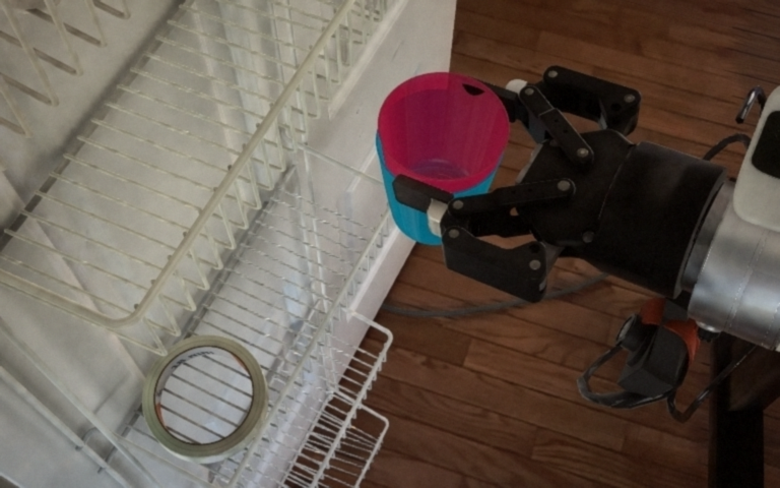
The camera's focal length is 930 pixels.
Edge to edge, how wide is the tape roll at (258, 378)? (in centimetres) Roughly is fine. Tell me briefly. Roughly 10 centimetres.
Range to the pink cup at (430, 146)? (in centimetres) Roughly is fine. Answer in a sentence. I'd say 62 centimetres.
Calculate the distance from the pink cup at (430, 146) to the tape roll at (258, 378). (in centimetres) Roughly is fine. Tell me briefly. Just about 26 centimetres.
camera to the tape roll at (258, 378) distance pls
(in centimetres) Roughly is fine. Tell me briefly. Depth: 75 centimetres.
